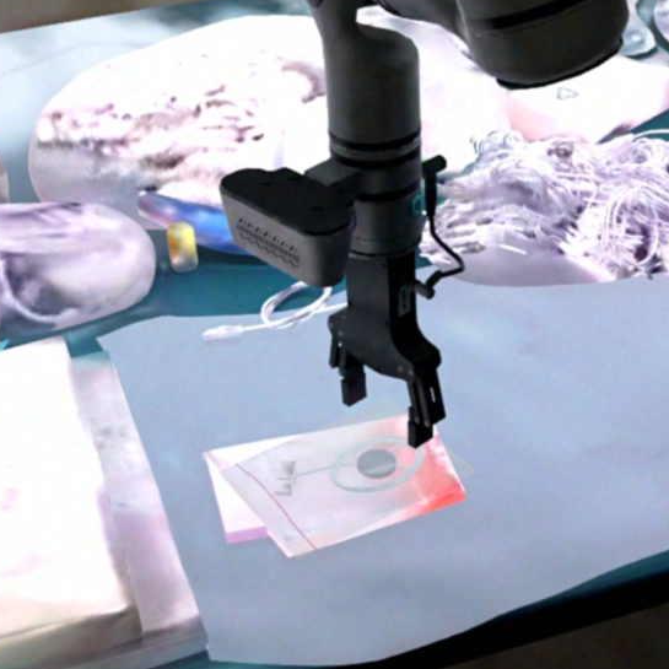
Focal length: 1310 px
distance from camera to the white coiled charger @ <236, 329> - 43.9 inches
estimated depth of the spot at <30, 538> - 33.5 inches
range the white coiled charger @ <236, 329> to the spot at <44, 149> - 12.1 inches
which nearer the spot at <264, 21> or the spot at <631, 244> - the spot at <631, 244>
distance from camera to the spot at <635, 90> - 55.9 inches
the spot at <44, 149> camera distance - 50.1 inches
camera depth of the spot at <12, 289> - 44.5 inches
